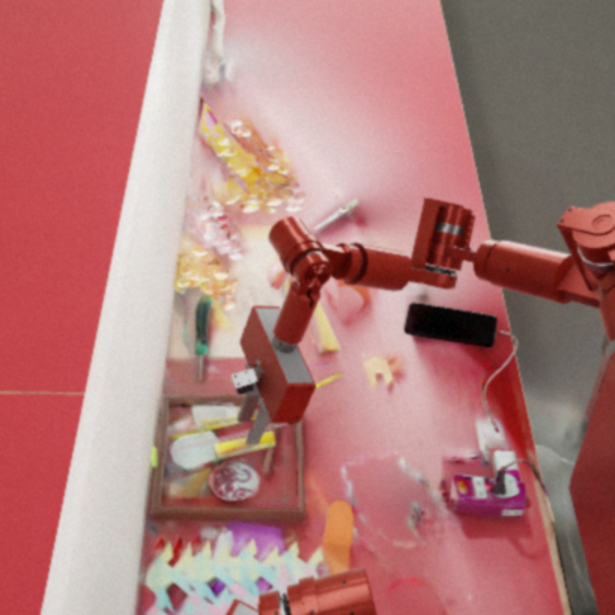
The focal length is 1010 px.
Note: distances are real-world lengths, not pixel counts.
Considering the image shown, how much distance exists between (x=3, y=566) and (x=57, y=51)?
140.7cm

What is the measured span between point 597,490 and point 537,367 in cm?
167.2

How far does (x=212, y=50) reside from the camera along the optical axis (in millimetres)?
2366

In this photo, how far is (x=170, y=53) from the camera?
67.05 inches

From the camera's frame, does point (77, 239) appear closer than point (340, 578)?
No

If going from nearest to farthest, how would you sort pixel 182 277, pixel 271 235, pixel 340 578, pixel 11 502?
pixel 340 578 → pixel 271 235 → pixel 11 502 → pixel 182 277

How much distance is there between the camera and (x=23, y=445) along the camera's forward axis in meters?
1.559

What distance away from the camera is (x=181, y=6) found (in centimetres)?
185.9

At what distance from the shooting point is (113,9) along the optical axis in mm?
2557

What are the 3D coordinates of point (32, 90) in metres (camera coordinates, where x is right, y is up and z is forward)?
(-0.628, 0.494, 2.280)

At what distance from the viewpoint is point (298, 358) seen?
1405mm

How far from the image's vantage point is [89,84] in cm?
230.1

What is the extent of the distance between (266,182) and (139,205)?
67.4 cm

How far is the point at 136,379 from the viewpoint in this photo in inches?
53.41

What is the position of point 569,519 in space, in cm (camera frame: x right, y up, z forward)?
(56.3, -45.7, 222.7)

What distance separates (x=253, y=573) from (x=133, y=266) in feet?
1.492

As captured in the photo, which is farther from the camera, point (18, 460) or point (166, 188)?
point (166, 188)

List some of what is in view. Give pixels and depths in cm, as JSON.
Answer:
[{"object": "orange paper strip", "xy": [331, 551], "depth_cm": 144.0}, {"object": "yellow paper flowers", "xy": [253, 190], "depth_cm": 199.1}, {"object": "woven paper braid", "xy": [293, 570], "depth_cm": 141.1}, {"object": "flat black box", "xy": [432, 322], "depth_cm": 176.0}]
